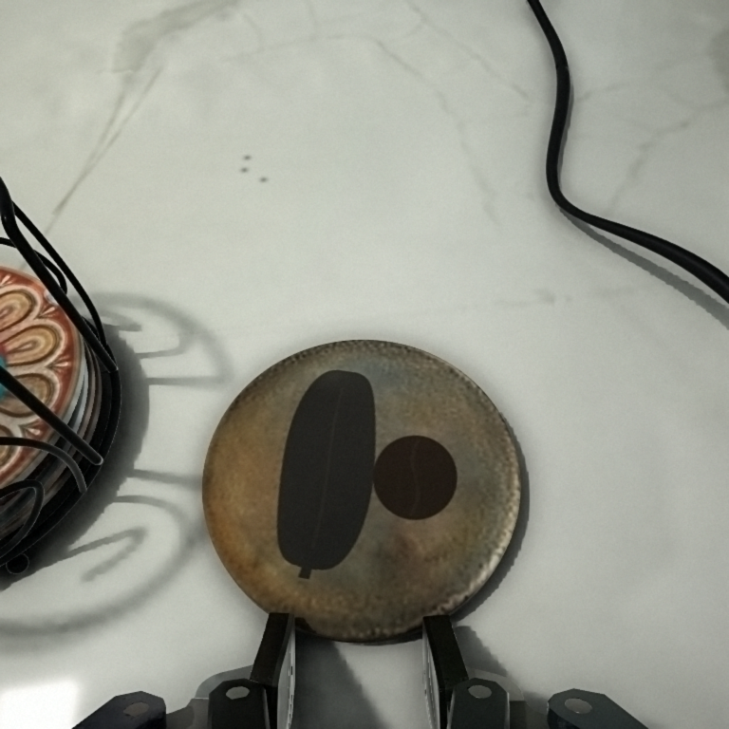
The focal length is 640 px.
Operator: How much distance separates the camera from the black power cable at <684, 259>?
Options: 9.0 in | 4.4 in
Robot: 9.0 in
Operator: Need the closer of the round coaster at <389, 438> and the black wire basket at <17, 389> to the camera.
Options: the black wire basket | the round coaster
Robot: the black wire basket
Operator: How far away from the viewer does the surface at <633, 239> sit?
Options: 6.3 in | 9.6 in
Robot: 9.6 in
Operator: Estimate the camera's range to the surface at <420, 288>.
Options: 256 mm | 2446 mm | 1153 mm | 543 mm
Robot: 256 mm
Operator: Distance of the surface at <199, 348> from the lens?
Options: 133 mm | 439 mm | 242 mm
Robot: 242 mm
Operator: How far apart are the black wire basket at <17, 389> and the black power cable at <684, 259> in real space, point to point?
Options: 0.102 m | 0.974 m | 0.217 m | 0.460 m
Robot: 0.217 m
